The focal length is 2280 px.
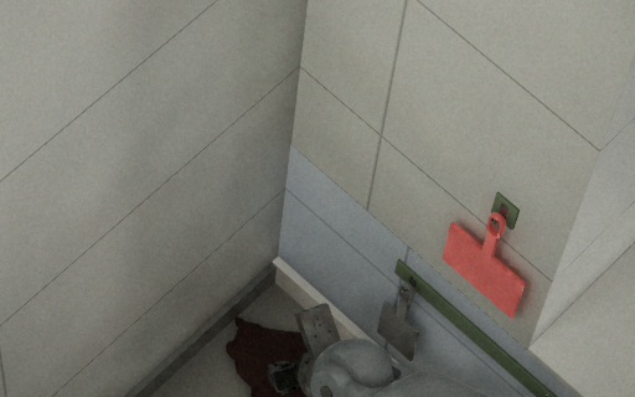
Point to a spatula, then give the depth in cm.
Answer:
(396, 325), 288.3 cm

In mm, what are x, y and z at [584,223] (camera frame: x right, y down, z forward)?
(286, 27, 2441)

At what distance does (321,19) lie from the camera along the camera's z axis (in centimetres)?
250.7

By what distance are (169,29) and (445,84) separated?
1.039ft

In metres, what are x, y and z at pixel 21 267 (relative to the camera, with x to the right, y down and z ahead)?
(-0.309, 0.072, 2.385)

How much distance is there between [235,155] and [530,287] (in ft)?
1.247

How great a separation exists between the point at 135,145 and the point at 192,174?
0.201 m

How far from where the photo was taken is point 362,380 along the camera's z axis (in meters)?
2.671

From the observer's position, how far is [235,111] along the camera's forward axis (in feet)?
8.407

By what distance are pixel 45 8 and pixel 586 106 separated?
54.6 cm

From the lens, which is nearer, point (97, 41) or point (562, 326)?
point (97, 41)

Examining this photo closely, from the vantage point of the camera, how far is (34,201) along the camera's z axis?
229.2 cm

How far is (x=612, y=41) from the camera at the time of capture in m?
2.106

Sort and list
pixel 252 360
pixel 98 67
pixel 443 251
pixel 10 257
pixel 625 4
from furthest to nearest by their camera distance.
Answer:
pixel 252 360 > pixel 443 251 > pixel 10 257 > pixel 98 67 > pixel 625 4

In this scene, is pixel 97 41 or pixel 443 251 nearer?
pixel 97 41

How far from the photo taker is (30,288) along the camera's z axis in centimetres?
244.5

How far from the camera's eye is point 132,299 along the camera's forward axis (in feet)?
8.942

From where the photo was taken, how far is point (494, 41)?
2.264 meters
